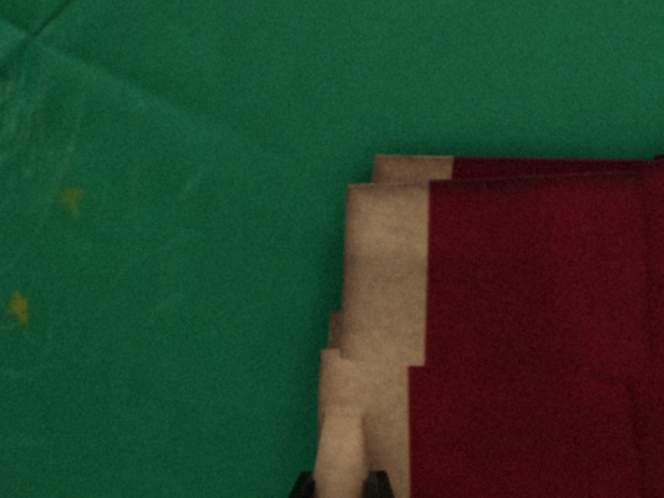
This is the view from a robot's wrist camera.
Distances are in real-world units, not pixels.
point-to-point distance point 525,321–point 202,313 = 11.4 centimeters.
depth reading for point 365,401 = 11.8 centimeters.
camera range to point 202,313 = 17.2 centimeters.
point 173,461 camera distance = 17.5 centimeters.
